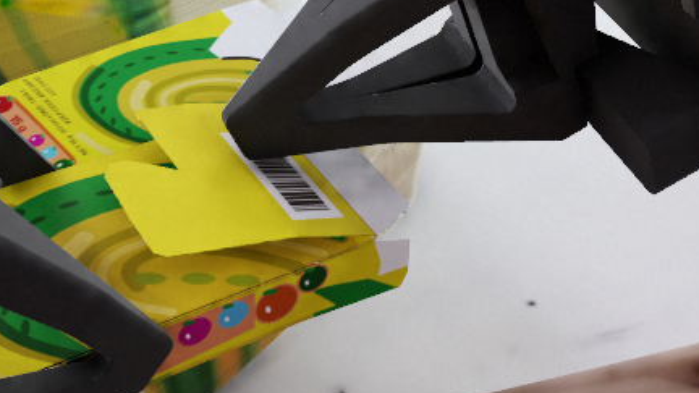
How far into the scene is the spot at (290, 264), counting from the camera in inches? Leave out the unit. 9.8
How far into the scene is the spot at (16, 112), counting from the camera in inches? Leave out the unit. 15.5
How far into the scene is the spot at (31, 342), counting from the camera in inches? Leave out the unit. 9.0
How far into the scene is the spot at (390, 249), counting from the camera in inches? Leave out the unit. 10.3
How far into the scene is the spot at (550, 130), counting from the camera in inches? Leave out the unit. 10.6
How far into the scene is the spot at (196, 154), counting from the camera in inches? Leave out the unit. 10.3
